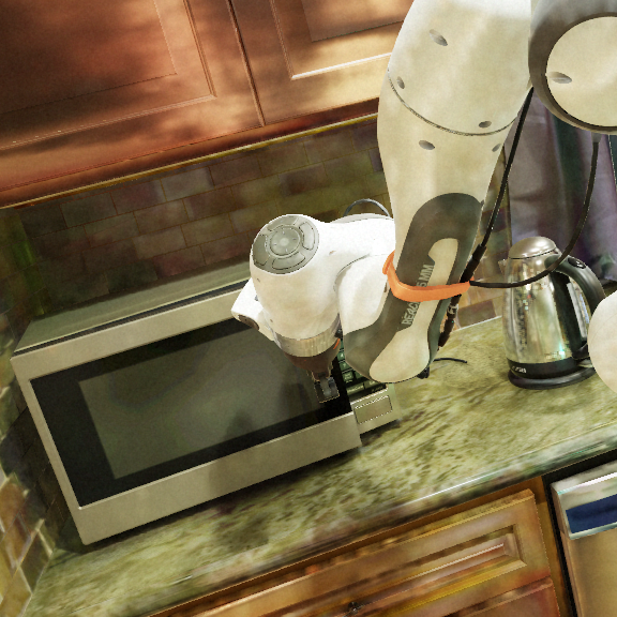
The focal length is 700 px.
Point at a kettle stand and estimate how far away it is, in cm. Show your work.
Pixel: (540, 384)
Edge pixels: (508, 380), (588, 378)
Span in the image = √((588 − 508)² + (380 − 378)²) = 80 px
True span ≈ 13.5 cm
Distance = focal length × true span ÷ span in the image = 700 × 13.5 ÷ 80 = 118.1 cm
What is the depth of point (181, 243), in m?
1.437
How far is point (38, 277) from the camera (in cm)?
136.1
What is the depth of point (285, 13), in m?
1.025
